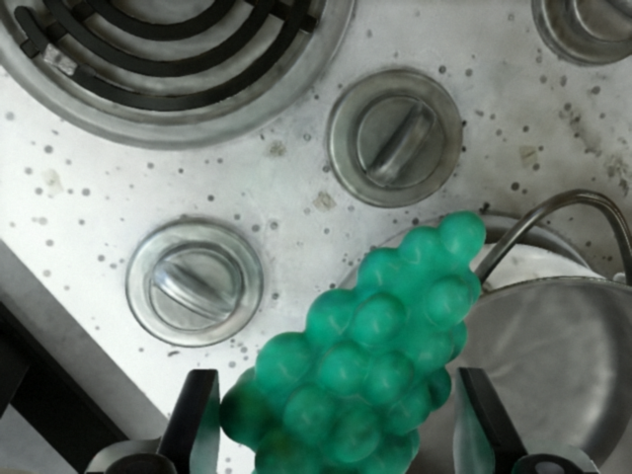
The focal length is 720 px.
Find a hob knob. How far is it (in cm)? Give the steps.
Position in the image: (385, 133)
Opposite edges: (397, 92), (397, 188)
Apparent size = 188 - 92 = 96 px
True size ≈ 3.6 cm
Depth = focal length · true size / apparent size = 720 · 3.6 / 96 = 27.0 cm
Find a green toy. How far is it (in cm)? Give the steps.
Position in the image: (352, 400)
Opposite edges: (320, 294), (428, 415)
Apparent size = √((428 - 320)² + (415 - 294)²) = 162 px
True size ≈ 3.4 cm
Depth = focal length · true size / apparent size = 720 · 3.4 / 162 = 15.1 cm
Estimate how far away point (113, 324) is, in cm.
28.3
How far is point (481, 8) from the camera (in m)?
0.266
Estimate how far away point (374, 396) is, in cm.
14.7
